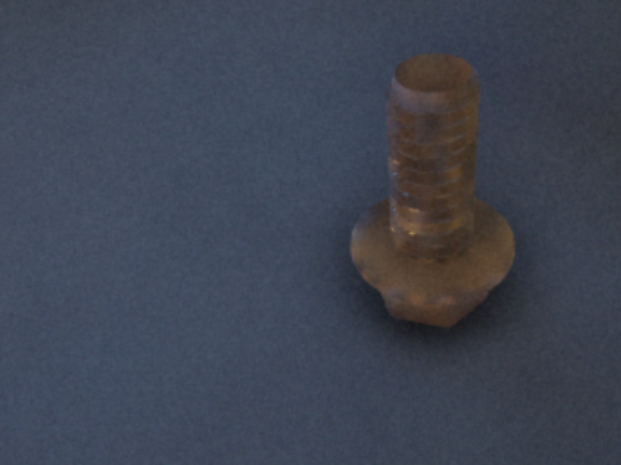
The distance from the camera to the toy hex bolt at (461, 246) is 153 millimeters.
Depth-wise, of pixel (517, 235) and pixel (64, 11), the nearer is pixel (517, 235).
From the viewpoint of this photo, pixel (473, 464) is 138 millimeters away.
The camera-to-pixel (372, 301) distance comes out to 168 millimeters.
